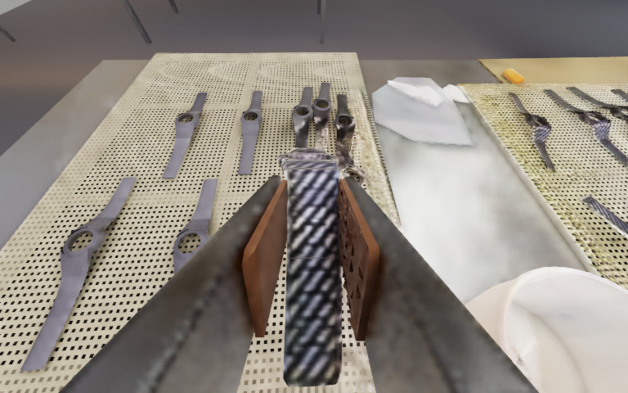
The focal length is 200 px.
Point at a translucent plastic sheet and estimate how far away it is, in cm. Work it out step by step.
Pixel: (437, 123)
Edges: (372, 107), (459, 112)
Apparent size = sqrt((459 - 372)^2 + (112 - 107)^2) = 87 px
Physical size ≈ 16.8 cm
Distance = focal length * physical size / apparent size = 200 * 16.8 / 87 = 38.6 cm
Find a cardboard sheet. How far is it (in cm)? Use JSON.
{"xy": [564, 67], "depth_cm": 48.4}
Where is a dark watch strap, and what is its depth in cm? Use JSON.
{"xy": [343, 144], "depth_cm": 32.4}
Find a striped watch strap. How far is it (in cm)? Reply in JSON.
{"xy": [597, 126], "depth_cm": 33.7}
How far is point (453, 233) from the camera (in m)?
0.259
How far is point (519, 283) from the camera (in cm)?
15.2
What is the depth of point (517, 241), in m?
0.255
